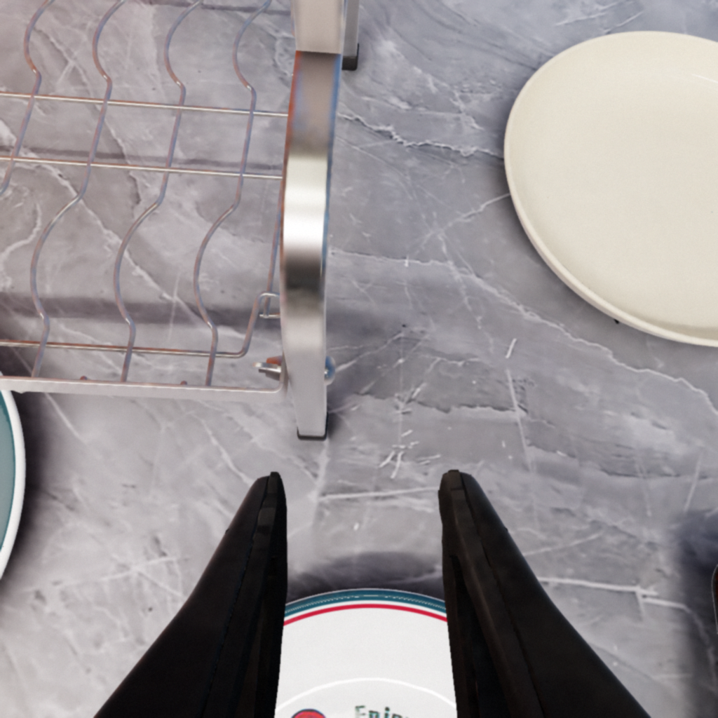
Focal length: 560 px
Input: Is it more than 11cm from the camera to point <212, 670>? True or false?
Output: False
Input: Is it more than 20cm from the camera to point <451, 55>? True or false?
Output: True
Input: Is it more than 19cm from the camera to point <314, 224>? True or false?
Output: False
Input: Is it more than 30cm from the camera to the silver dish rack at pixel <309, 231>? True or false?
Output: False
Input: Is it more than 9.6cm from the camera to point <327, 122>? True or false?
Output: True
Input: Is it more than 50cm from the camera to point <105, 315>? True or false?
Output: False
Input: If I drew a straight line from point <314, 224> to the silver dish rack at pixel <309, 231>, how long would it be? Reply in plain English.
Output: Estimated: 0.2cm.
